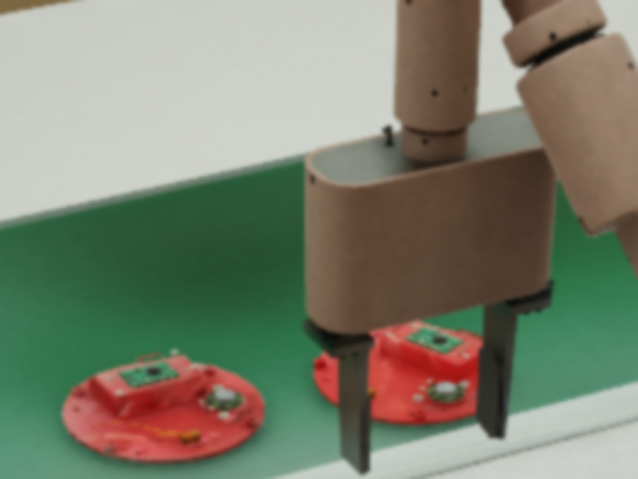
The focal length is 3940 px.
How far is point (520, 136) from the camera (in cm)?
221.9
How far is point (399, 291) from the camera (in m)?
2.203
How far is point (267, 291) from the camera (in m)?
2.648
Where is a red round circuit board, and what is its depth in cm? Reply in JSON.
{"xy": [192, 400], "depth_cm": 250.2}
